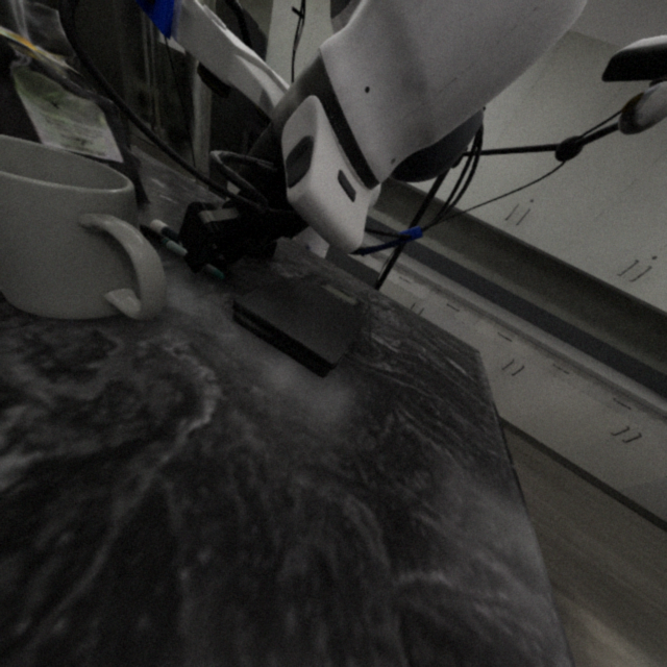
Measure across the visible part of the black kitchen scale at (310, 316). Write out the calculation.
Physical size: about 12.8 cm
Edge pixels: (259, 286), (351, 345)
Apparent size = sqrt((351 - 259)^2 + (345 - 286)^2) = 109 px
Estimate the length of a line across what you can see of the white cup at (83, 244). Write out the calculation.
Physical size: about 12.3 cm
Edge pixels: (83, 157), (83, 319)
Apparent size = 319 - 157 = 162 px
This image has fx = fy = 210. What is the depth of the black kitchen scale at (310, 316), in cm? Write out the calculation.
Depth = focal length * physical size / apparent size = 210 * 12.8 / 109 = 24.7 cm
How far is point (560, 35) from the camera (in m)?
0.114
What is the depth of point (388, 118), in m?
0.131
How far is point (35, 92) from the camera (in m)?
0.245
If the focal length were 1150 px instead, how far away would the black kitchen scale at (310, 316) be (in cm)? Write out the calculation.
Depth = focal length * physical size / apparent size = 1150 * 12.8 / 109 = 135.0 cm
